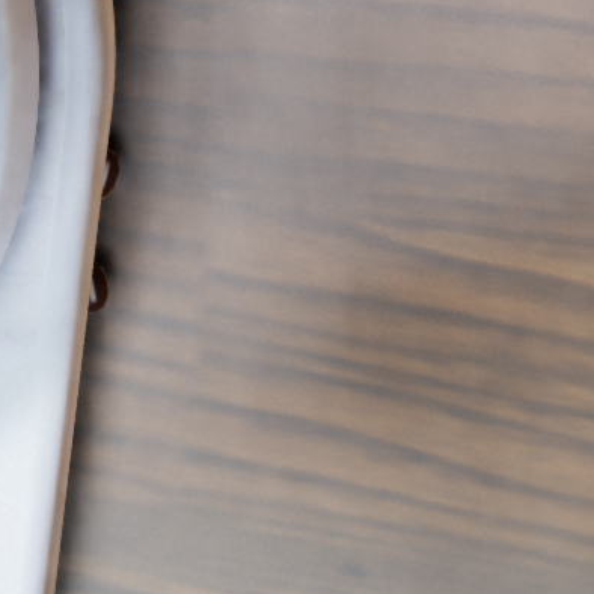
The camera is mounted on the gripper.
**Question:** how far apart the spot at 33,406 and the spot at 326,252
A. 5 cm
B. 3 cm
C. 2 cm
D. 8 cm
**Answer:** A

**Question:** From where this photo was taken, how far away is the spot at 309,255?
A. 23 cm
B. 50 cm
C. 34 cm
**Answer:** A

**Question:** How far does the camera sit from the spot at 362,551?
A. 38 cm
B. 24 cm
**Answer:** B

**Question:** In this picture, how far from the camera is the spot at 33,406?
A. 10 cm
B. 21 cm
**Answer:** B

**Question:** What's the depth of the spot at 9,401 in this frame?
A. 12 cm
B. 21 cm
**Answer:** B

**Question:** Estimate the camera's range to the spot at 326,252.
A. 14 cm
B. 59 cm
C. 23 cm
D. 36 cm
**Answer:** C

